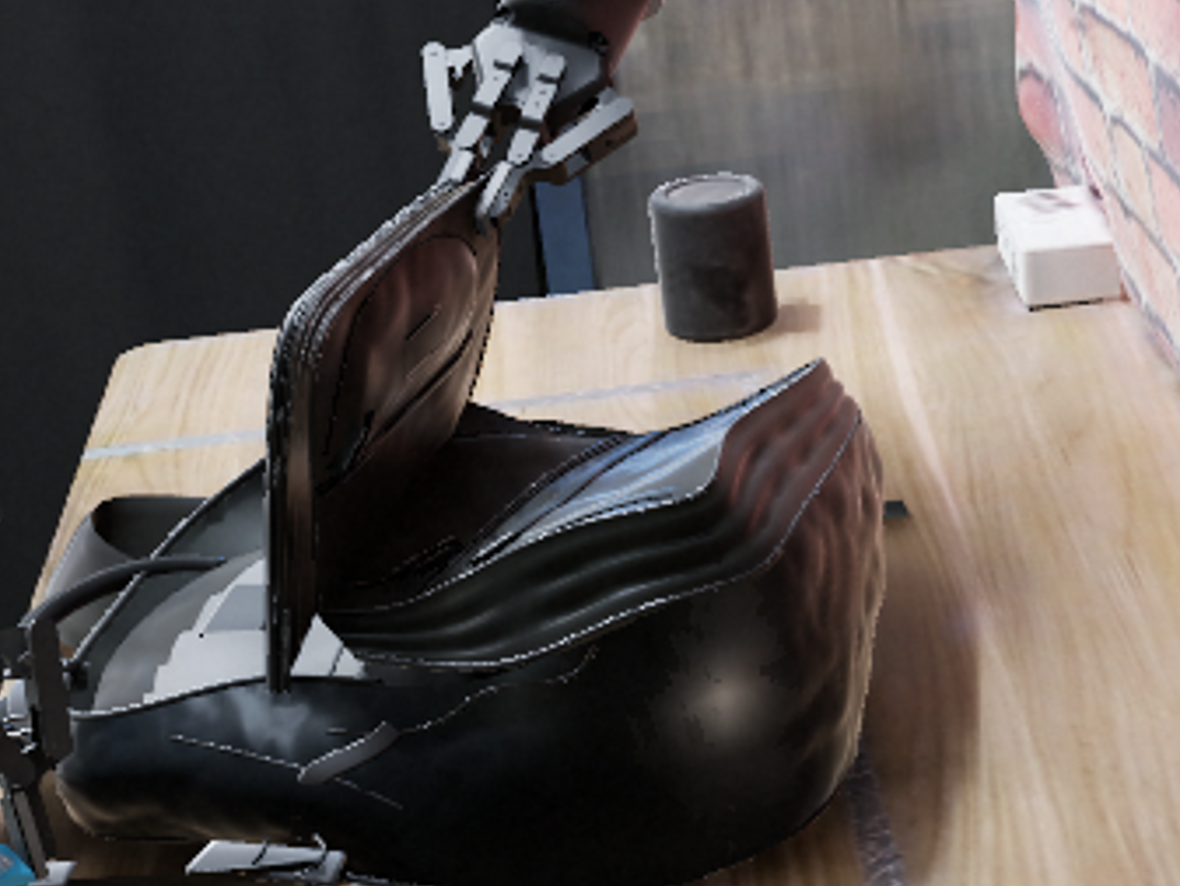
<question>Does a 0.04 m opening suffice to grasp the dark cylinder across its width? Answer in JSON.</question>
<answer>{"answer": false}</answer>
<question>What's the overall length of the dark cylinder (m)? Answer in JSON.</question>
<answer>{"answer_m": 0.12}</answer>
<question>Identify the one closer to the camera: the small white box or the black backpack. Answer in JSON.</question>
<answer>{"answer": "black backpack"}</answer>
